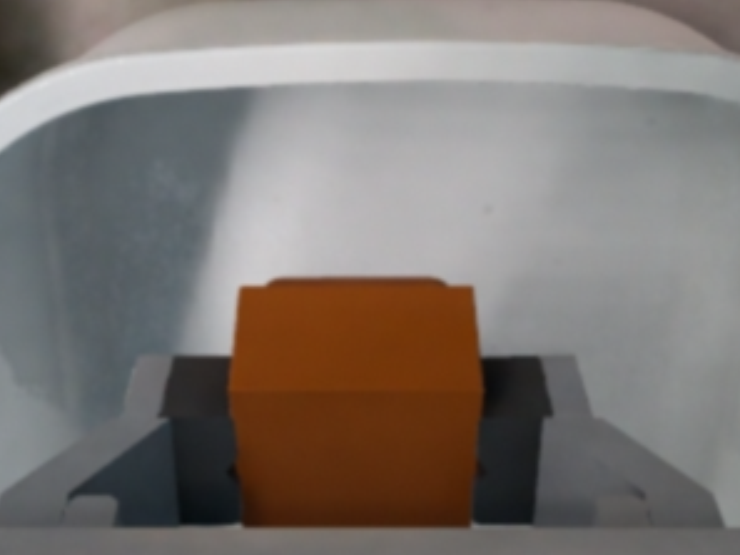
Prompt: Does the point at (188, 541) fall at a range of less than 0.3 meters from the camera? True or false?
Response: true

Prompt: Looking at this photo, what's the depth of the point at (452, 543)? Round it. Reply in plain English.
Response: The point at (452, 543) sits 0.13 meters from the camera.

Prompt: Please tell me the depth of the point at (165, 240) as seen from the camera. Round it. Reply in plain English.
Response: The point at (165, 240) lies at roughly 0.26 meters from the camera.

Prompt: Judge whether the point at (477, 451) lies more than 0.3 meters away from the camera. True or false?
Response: false

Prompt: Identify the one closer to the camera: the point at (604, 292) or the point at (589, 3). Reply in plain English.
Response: Between the point at (604, 292) and the point at (589, 3), the one closer to the camera is the point at (589, 3).

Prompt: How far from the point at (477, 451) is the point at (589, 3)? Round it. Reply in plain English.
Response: Measured in 3D, the distance from the point at (589, 3) to the point at (477, 451) is 0.09 meters.

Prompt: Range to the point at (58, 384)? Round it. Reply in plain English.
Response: From the viewpoint of this photo, the point at (58, 384) is 0.27 meters away.

